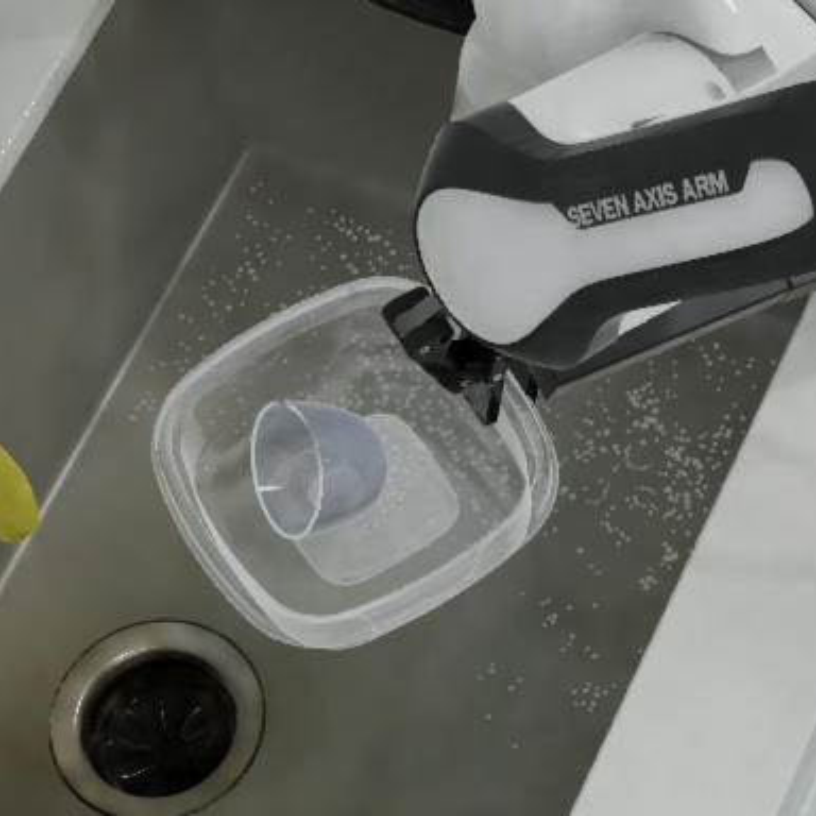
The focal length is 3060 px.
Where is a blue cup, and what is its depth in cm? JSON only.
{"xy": [330, 440], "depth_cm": 138.5}
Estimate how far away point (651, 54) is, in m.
1.125
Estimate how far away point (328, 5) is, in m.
1.654
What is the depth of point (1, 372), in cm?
161.5
